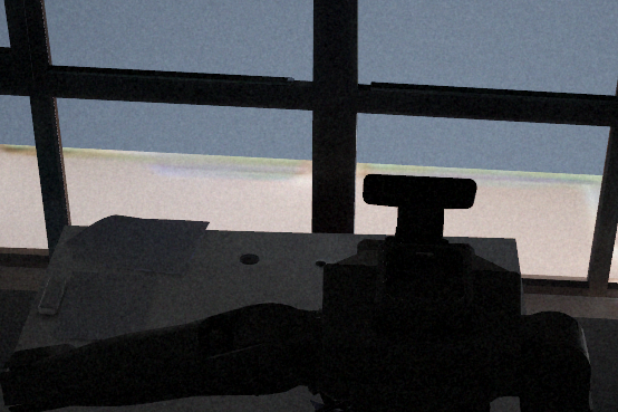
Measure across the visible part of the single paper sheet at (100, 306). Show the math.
Real size ~ 20.9 cm
Endpoints: (62, 304), (149, 310)
Size in the image = sqrt((149 - 62)**2 + (310 - 304)**2) = 87 px
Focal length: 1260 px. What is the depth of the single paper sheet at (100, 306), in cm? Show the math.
Depth = focal length * real size / size in the image = 1260 * 20.9 / 87 = 302.7 cm
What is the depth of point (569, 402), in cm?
194.7
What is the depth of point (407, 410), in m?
1.71
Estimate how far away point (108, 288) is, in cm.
309.9
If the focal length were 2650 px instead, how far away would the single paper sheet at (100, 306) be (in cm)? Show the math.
Depth = focal length * real size / size in the image = 2650 * 20.9 / 87 = 636.6 cm
